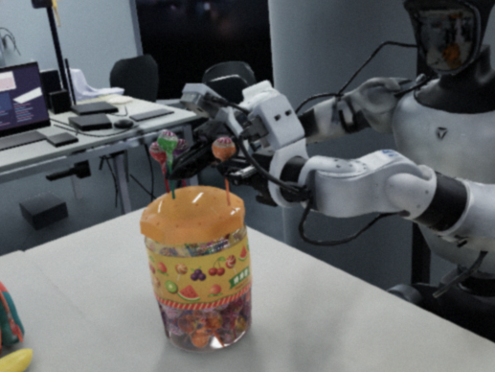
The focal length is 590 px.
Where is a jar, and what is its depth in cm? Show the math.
Pixel: (221, 316)
Edges: (155, 297), (251, 283)
Apparent size = sqrt((251 - 155)^2 + (297 - 283)^2) = 97 px
Real size ≈ 14.0 cm
Distance = focal length * real size / apparent size = 590 * 14.0 / 97 = 85.2 cm
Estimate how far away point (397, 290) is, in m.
1.114
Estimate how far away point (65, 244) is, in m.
1.260
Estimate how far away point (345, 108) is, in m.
0.967
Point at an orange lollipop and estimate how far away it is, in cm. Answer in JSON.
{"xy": [226, 147], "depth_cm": 71.2}
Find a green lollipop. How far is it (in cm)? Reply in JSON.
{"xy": [165, 139], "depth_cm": 76.6}
